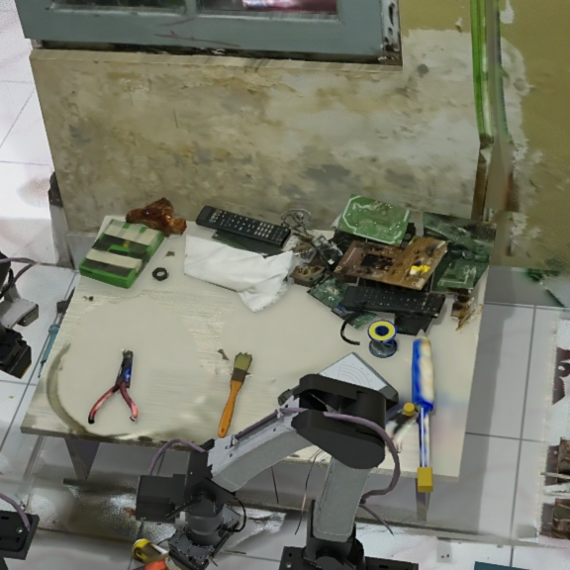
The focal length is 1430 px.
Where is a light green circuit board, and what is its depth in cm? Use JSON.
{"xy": [355, 213], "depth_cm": 262.1}
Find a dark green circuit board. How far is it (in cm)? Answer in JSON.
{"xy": [480, 230], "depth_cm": 258.7}
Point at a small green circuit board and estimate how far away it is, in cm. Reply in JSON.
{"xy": [456, 274], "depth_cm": 254.3}
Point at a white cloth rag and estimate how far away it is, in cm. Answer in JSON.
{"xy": [257, 277], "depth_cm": 263.0}
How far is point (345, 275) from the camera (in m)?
2.630
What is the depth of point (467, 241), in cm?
258.3
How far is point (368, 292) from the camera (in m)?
2.557
